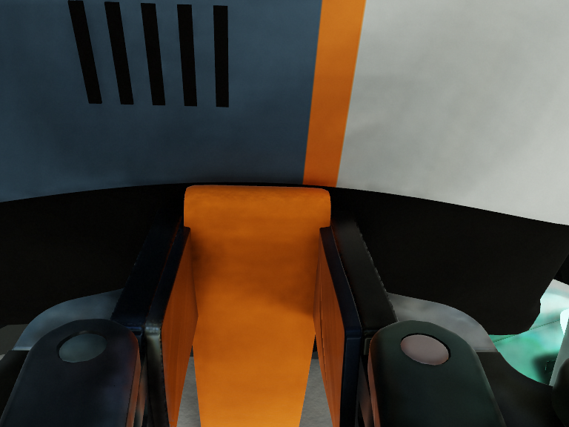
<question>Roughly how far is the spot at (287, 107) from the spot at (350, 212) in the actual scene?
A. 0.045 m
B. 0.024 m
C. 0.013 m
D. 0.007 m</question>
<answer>B.</answer>
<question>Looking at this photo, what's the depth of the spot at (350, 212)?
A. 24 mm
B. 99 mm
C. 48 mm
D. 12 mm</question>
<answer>B.</answer>
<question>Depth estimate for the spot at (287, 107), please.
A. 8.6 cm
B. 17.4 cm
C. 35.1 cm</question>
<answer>A.</answer>
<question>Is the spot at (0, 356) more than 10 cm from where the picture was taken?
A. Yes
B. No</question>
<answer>A.</answer>
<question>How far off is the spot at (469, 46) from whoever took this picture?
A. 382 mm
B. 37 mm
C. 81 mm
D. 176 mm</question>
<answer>C.</answer>
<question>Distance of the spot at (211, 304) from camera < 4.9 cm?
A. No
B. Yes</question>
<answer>A.</answer>
